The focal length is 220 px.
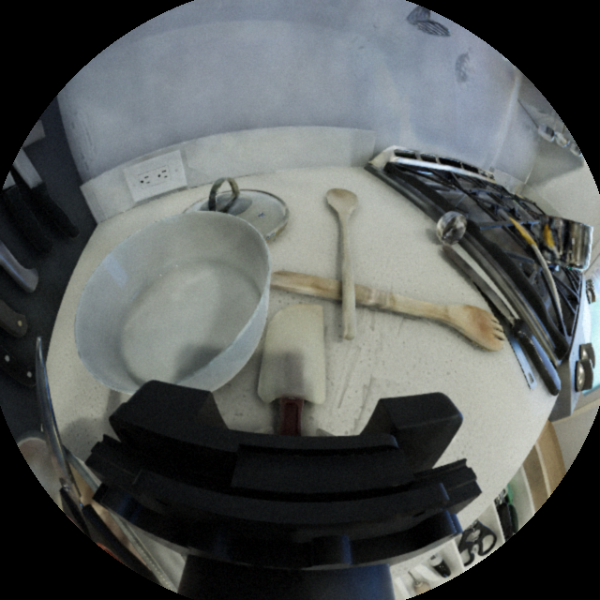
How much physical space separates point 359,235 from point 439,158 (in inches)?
20.21

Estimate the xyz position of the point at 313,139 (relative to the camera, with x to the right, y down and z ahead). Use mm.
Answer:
(30, -349, 387)

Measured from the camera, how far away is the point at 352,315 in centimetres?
17.5

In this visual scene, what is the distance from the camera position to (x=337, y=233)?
28.5 centimetres

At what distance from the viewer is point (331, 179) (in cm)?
40.7

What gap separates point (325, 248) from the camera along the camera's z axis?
26.4 cm

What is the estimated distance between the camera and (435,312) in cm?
19.6

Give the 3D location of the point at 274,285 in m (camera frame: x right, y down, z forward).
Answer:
(-0.026, -0.014, 0.216)

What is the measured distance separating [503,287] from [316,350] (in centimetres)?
31.2

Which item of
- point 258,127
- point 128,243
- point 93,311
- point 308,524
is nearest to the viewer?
point 308,524

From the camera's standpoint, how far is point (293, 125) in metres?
0.36

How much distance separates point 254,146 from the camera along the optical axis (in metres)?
0.36

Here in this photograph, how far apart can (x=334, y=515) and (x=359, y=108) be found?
0.60 meters

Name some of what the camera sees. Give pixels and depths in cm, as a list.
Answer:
- stovetop grates (514,276): 21.6 cm
- wooden spork (469,322): 19.6 cm
- black handled knife (526,337): 17.2 cm
- spatula (295,328): 18.7 cm
- bowl (203,272): 22.4 cm
- kitchen knife (73,232): 21.8 cm

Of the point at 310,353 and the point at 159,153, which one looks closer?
the point at 310,353

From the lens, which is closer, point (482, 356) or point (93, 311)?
point (93, 311)

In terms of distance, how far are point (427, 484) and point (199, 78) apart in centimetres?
51.7

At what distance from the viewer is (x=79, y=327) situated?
0.363ft
